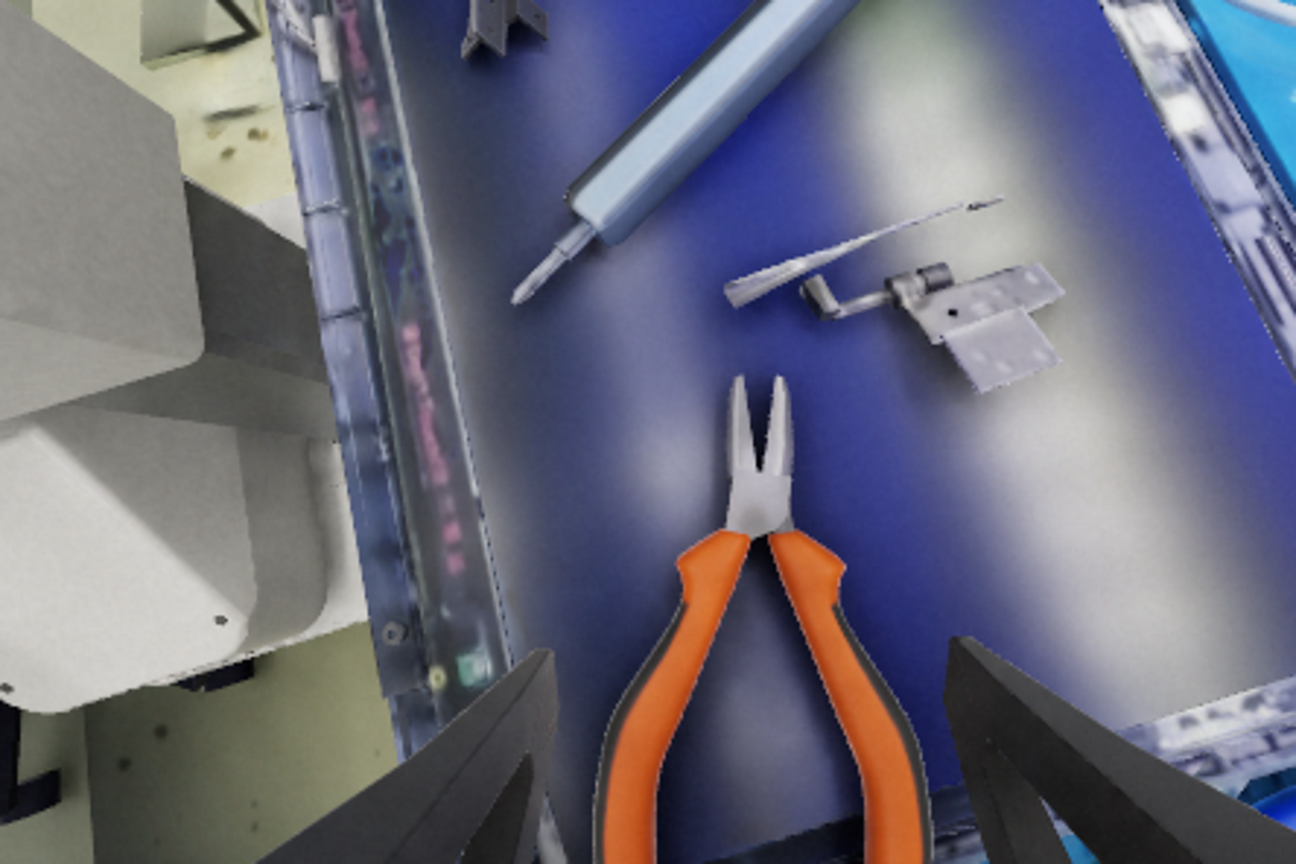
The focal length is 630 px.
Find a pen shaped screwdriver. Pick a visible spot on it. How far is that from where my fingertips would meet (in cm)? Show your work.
Where the fingertips would meet: pixel (747, 674), depth ≈ 10.6 cm
Pen shaped screwdriver: pixel (599, 205), depth ≈ 16.3 cm
Forward = object depth - fingertip depth = 16.3 - 10.6 = 5.7 cm
Right of the fingertips ≈ -3.4 cm
Down from the fingertips ≈ -9.1 cm
Total distance = √(forward² + right² + down²) = √(5.7² + (-3.4)² + (-9.1)²) = 11.3 cm
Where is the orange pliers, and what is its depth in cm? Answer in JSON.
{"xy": [655, 707], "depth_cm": 13.8}
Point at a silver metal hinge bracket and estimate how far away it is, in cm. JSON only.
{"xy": [483, 18], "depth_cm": 17.5}
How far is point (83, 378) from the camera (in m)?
0.329
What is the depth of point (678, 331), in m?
0.170
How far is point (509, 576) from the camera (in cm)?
15.8
